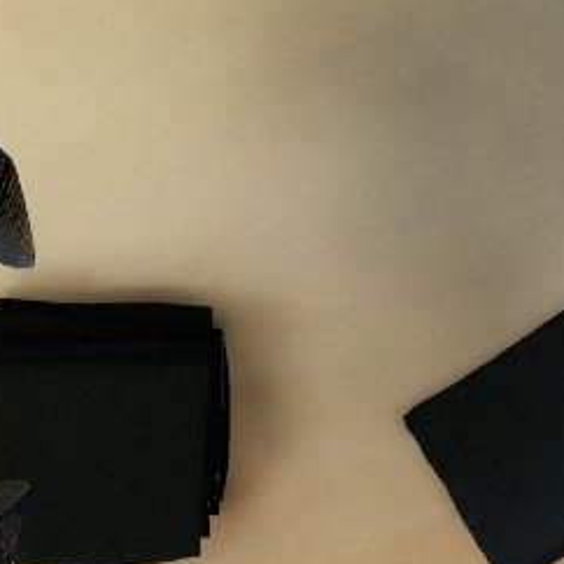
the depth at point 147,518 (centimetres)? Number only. 25.3
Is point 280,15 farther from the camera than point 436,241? no
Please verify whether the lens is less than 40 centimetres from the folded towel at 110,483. yes
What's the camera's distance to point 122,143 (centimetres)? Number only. 22.3
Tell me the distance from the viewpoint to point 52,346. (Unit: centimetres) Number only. 22.3
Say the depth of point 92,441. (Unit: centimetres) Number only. 23.0
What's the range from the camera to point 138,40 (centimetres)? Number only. 20.4
